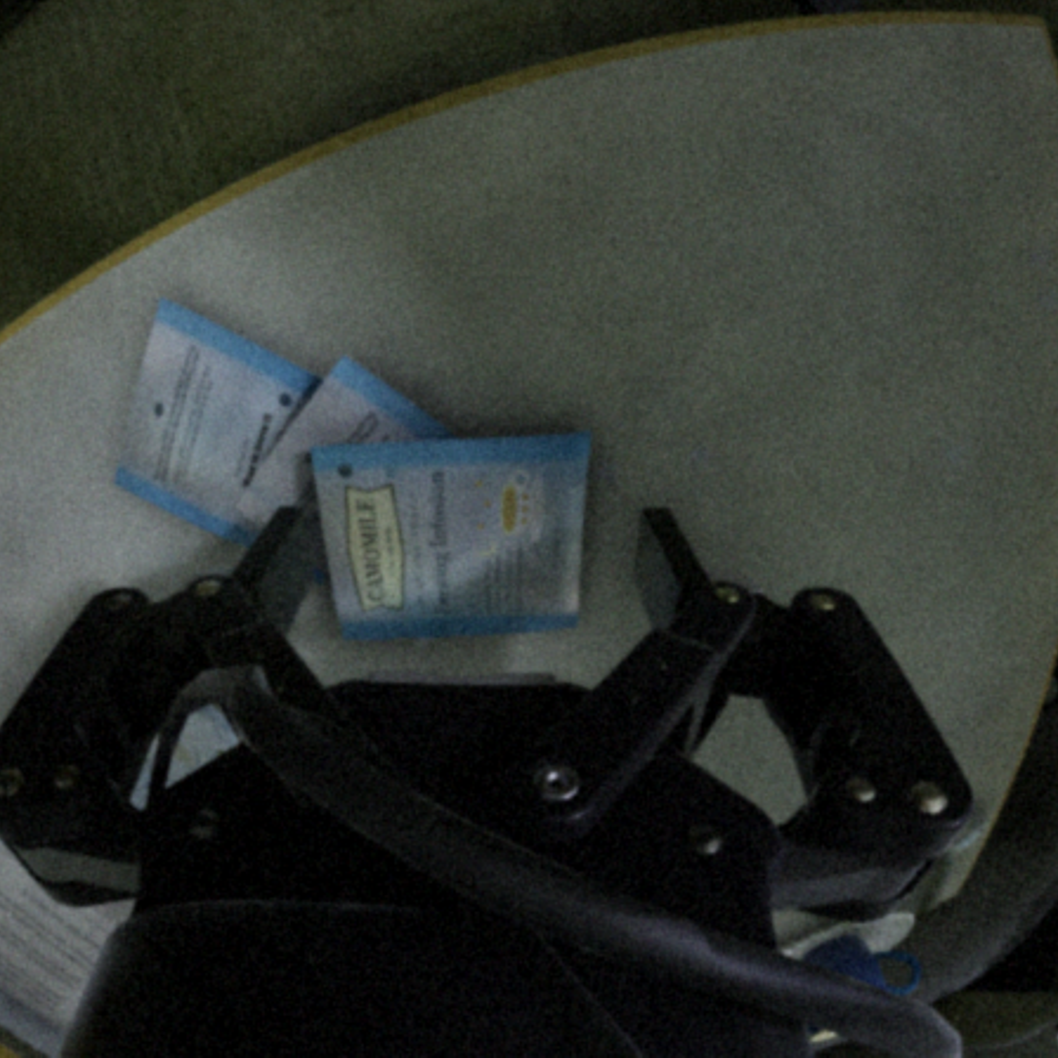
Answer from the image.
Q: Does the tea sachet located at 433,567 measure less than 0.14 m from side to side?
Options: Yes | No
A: Yes
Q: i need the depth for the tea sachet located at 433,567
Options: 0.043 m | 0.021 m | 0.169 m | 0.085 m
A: 0.169 m
